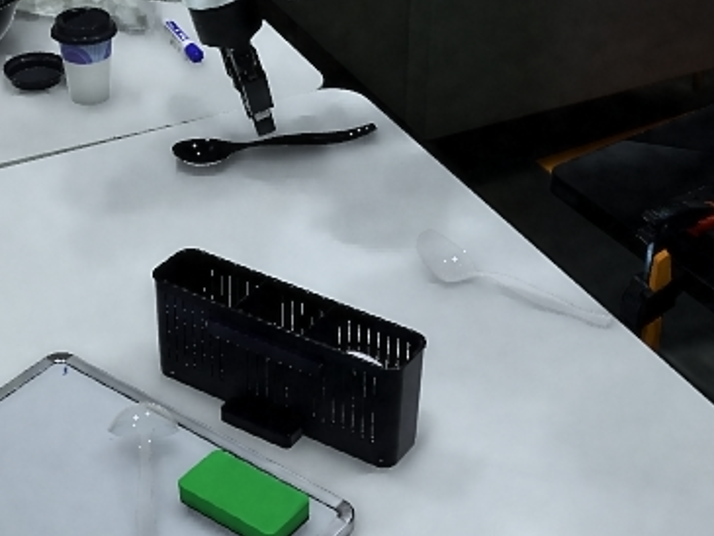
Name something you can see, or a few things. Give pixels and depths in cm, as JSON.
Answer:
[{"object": "green eraser", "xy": [274, 523], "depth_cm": 117.5}, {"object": "black spoon", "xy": [208, 155], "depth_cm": 171.1}, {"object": "black open box", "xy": [210, 327], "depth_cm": 129.8}, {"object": "clear spoon", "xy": [450, 259], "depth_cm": 153.7}, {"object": "black cup lid", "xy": [38, 75], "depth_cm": 187.9}]

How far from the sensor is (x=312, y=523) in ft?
3.97

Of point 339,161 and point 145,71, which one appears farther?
point 145,71

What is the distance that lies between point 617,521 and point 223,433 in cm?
35.1

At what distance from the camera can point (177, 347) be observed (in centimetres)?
135.0

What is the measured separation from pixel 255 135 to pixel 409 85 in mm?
1188

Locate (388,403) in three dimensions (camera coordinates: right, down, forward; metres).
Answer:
(0.026, 0.115, 1.239)

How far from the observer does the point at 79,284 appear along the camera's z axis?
4.923 feet

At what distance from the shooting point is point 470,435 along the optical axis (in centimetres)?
132.2

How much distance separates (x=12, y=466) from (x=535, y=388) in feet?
1.59

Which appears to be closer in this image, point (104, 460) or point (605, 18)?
point (104, 460)

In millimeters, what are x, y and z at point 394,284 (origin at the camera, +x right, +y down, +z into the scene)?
(38, 17, 1509)

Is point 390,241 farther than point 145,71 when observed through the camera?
No

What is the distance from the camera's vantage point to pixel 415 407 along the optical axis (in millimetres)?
1278

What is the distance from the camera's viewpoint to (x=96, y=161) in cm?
170.3

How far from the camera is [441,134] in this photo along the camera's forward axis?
9.572 ft

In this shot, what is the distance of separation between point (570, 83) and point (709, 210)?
1540 mm

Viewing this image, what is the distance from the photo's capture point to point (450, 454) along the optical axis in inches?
51.18
